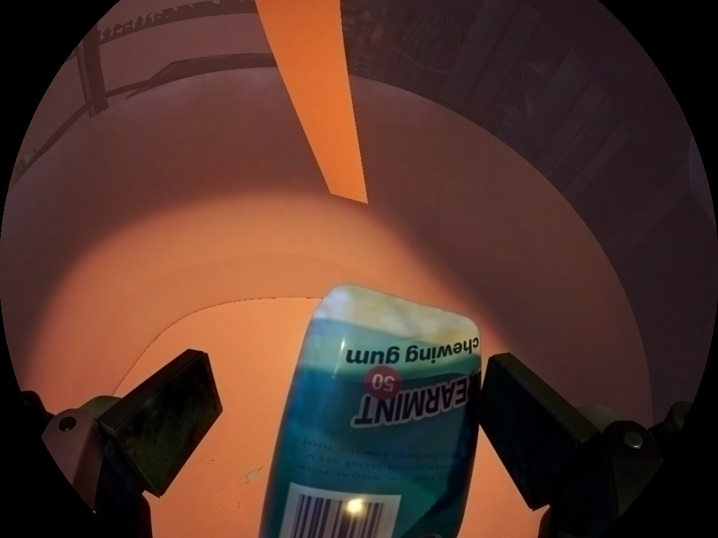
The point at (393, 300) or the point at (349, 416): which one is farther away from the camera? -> the point at (393, 300)
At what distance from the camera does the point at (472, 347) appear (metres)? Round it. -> 0.07 metres
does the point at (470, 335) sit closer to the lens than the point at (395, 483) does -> no
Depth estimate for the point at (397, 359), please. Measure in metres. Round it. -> 0.06 metres
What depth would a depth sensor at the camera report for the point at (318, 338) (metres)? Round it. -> 0.06 metres
